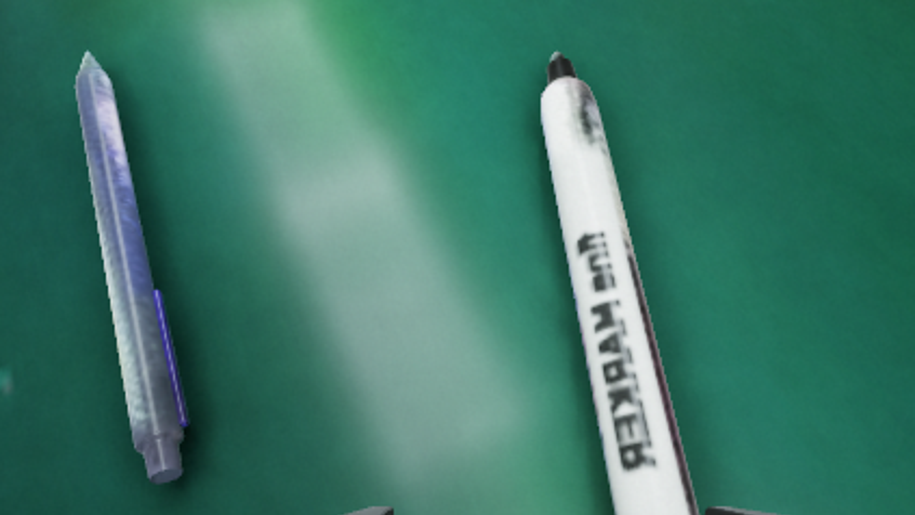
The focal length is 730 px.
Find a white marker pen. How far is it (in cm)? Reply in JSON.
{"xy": [572, 113], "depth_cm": 20.0}
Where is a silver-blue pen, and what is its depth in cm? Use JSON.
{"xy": [156, 444], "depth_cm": 15.8}
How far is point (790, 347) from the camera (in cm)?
17.8
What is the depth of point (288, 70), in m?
0.236
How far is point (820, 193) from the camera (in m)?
0.204
